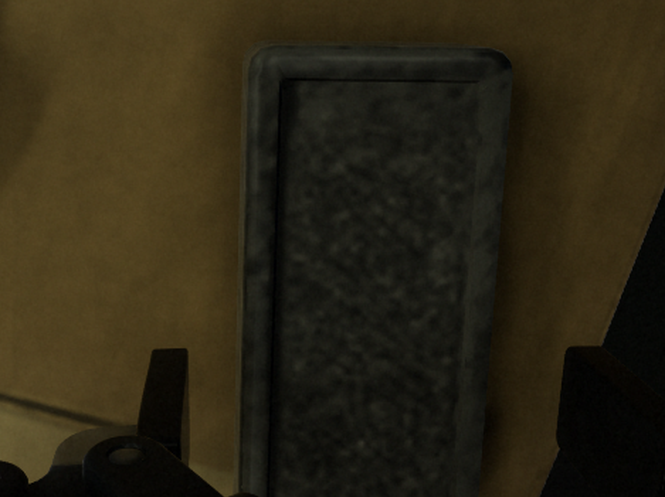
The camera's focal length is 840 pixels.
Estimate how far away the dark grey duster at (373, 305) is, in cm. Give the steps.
Real size ~ 5.1 cm
Edge pixels: (236, 302), (493, 308)
Size in the image = sqrt((493 - 236)**2 + (308 - 302)**2) = 257 px
Depth = focal length * real size / size in the image = 840 * 5.1 / 257 = 16.7 cm
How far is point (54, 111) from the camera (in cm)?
18.5
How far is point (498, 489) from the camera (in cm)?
20.6
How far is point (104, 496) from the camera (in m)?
0.108
